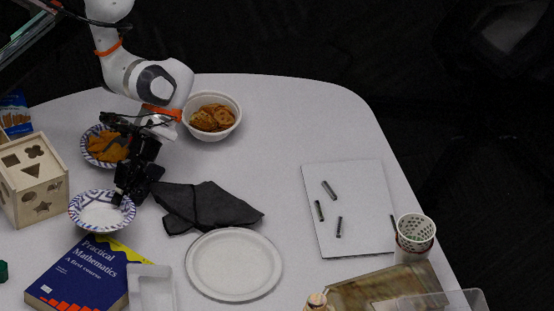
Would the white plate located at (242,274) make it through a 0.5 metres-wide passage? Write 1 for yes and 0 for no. 1
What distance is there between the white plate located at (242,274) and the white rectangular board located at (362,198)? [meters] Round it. 0.4
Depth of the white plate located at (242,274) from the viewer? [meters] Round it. 4.0
